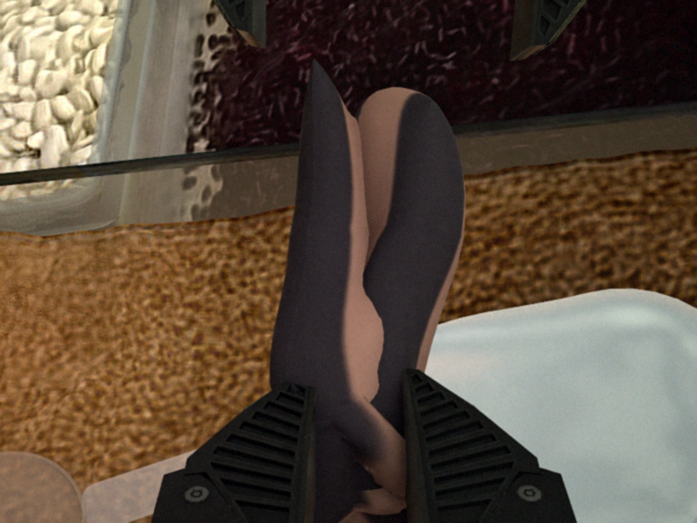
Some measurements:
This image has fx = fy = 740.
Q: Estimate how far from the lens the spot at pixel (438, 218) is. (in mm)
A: Looks like 192 mm.
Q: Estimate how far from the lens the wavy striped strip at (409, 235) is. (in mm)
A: Looks like 192 mm.
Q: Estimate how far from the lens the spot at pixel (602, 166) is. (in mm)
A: Looks like 382 mm.
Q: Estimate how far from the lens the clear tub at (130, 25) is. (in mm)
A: Looks like 544 mm.
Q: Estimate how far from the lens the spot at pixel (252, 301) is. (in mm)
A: Looks like 416 mm.
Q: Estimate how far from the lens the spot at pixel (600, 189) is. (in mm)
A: Looks like 375 mm.
